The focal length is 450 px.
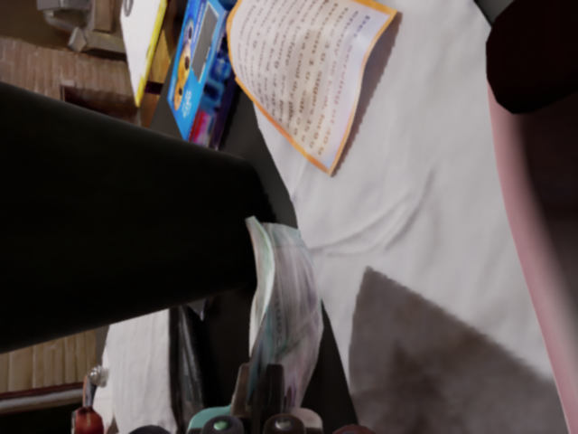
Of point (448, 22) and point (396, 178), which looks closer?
point (448, 22)

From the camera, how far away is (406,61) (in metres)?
0.330

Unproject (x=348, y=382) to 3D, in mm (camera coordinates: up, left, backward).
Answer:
(-136, -49, -374)

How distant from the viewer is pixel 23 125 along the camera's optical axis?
14.56 inches

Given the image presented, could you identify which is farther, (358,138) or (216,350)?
(216,350)

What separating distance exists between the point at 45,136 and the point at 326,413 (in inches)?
13.43

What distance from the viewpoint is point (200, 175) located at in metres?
0.468

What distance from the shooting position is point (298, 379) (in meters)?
0.238

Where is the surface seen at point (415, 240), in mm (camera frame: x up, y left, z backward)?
(-16, -89, -316)

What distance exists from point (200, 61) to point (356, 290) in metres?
0.388

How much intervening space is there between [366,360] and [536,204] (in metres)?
0.358

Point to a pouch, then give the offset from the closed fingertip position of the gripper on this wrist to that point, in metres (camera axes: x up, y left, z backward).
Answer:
[290,59], offset (0.204, -0.011, -0.228)

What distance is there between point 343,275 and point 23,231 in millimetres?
256

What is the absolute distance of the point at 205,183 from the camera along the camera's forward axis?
0.467 m

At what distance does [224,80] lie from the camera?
0.571 metres

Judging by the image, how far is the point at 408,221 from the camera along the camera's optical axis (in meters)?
0.319

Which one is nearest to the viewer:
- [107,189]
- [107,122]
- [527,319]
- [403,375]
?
[527,319]

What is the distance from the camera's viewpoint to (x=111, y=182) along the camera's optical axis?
0.398 m
